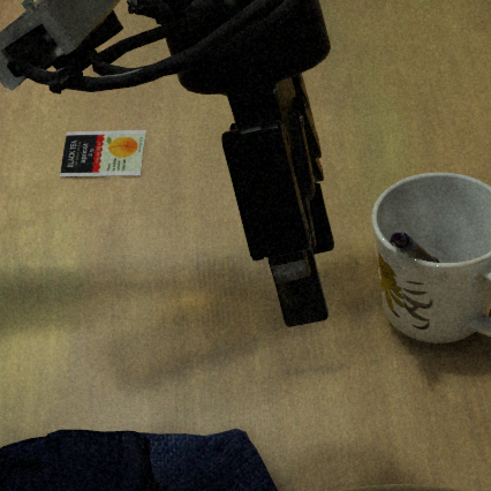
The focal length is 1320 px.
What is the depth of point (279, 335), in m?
0.930
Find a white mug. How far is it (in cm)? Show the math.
Location: (473, 233)
Opposite edges: (439, 173), (462, 338)
Size in pixels = sqrt((462 - 439)^2 + (338 - 173)^2) = 167 px
True size: about 11.6 cm
Depth = focal length * true size / size in pixels = 1320 * 11.6 / 167 = 91.7 cm
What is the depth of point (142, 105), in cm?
110.4
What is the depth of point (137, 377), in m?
0.900
